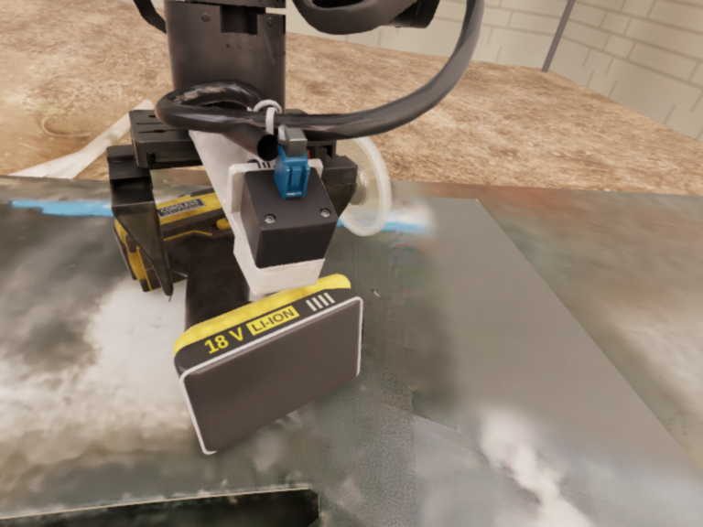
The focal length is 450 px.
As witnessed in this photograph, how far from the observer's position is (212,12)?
0.195 m

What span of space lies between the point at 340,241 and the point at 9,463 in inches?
10.96

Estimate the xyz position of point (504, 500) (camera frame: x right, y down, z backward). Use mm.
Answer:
(82, 126, -242)

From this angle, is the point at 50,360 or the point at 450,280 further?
the point at 450,280

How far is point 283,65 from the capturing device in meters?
0.227

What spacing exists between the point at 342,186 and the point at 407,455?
0.514 feet

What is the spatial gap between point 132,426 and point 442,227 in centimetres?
33.6

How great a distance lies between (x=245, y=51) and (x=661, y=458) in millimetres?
331

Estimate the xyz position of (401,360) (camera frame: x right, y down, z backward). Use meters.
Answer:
(0.034, 0.067, -0.311)

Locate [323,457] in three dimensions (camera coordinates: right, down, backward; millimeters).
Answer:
(-15, 105, -245)

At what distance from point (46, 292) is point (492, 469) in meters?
0.310

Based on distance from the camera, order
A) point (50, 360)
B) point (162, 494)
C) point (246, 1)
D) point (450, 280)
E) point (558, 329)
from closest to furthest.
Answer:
point (246, 1), point (162, 494), point (50, 360), point (558, 329), point (450, 280)

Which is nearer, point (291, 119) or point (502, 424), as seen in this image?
point (291, 119)

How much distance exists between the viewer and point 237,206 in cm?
18.6

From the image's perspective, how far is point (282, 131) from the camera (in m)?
0.155

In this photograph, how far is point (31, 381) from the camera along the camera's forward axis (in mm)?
254

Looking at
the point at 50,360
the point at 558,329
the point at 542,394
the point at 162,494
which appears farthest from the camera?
the point at 558,329

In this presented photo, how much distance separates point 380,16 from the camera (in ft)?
0.638

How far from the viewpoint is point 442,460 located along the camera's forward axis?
255mm

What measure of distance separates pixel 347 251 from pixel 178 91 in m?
0.232

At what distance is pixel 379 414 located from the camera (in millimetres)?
272

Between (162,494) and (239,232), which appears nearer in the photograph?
(239,232)

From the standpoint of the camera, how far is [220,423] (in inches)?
8.77
